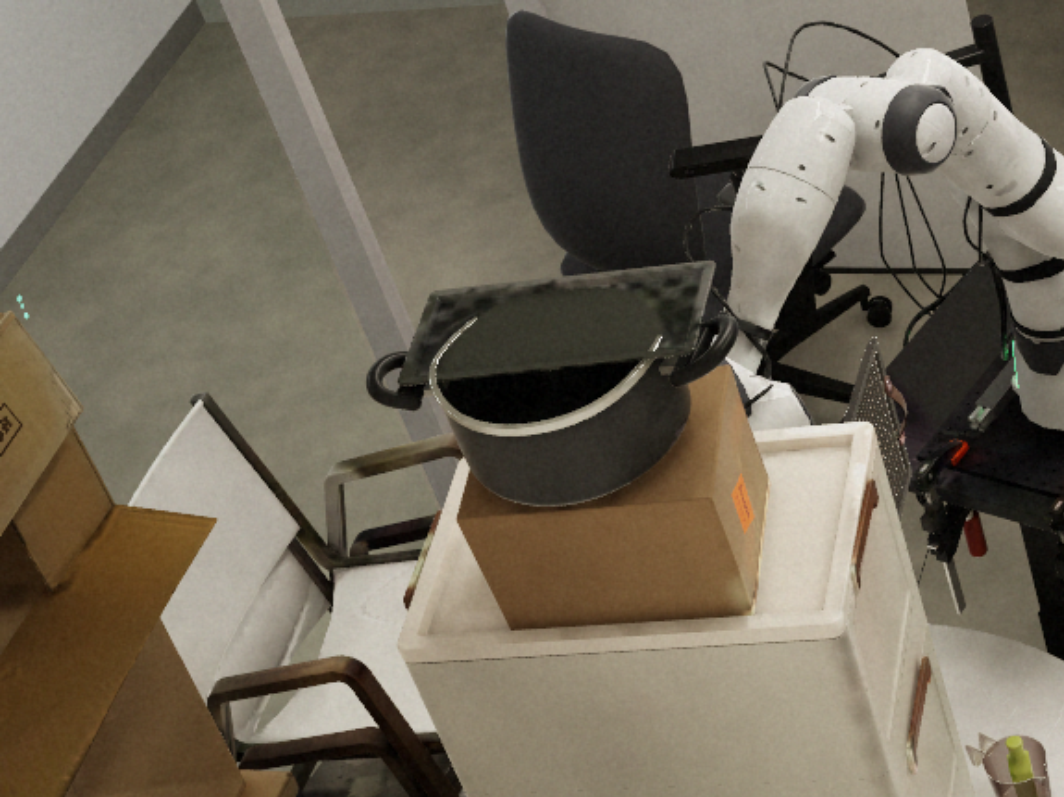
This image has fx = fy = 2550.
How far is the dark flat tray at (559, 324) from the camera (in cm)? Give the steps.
Physical span: about 30.3 cm
Edges: (412, 339), (706, 306)
Span in the image = sqrt((706 - 412)^2 + (339 - 306)^2) = 296 px
Distance from the camera = focal length * physical span / span in the image = 2550 * 30.3 / 296 = 261.0 cm
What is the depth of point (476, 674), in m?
2.593
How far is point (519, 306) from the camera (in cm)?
252.1
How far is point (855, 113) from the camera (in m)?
2.943
